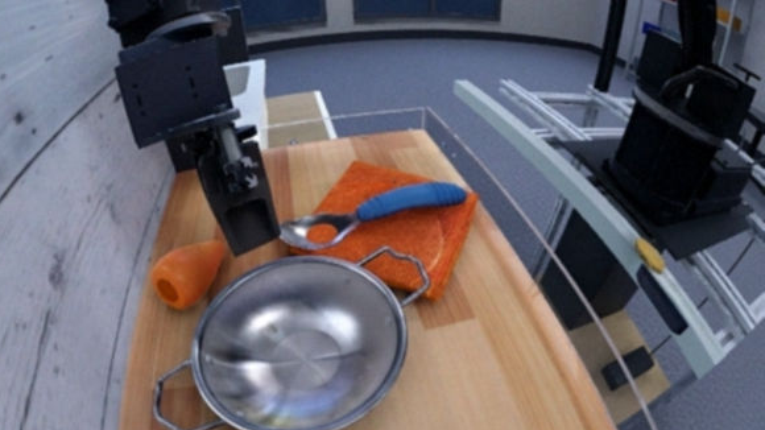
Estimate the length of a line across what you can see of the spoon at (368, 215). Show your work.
True size ≈ 12.5 cm
Edges: (283, 241), (462, 188)
Size in pixels = √((462 − 283)² + (241 − 188)²) = 187 px
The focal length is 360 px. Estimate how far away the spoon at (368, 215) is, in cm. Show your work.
Depth = focal length × true size / size in pixels = 360 × 12.5 / 187 = 24.1 cm
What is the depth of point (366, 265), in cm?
20.8
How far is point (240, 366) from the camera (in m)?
0.167
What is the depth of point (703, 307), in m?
0.773
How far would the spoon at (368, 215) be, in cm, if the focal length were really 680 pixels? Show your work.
Depth = focal length × true size / size in pixels = 680 × 12.5 / 187 = 45.5 cm
